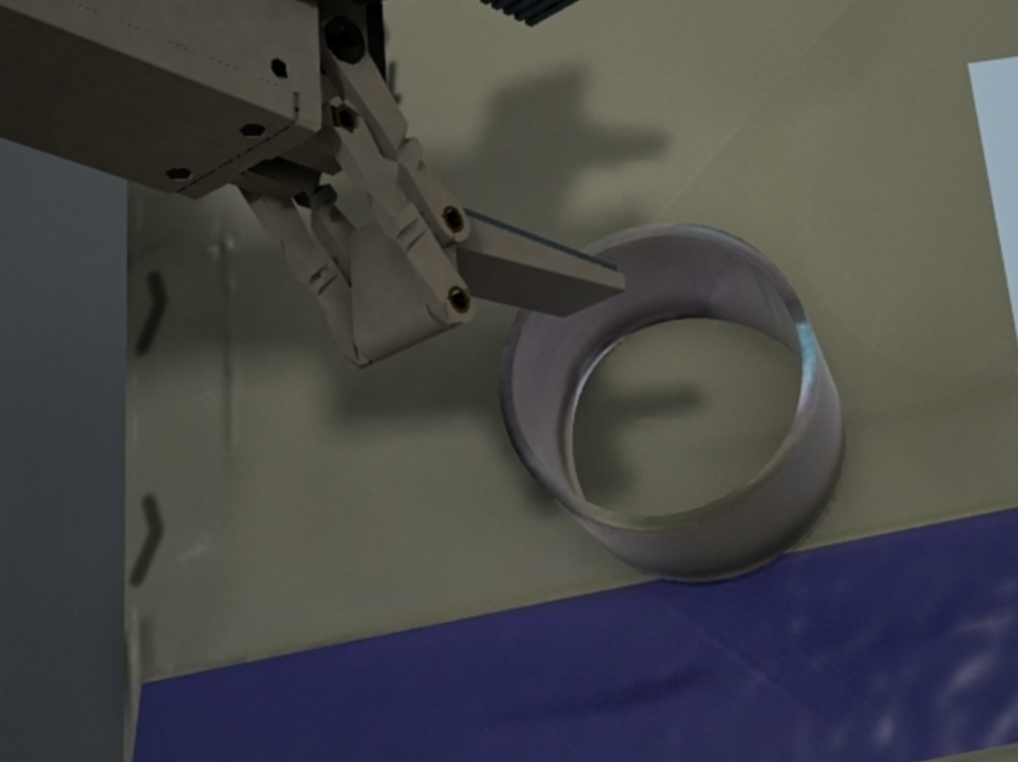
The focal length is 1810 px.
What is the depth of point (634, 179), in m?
0.56
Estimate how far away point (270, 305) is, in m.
0.58
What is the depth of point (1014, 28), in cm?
54.8
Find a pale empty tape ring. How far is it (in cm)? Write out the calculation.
Location: (692, 286)
Edges: (569, 514), (794, 289)
Size in the image = √((794 − 569)² + (514 − 289)²) = 318 px
True size ≈ 8.3 cm
Distance from the camera = focal length × true size / size in the image = 1810 × 8.3 / 318 = 47.2 cm
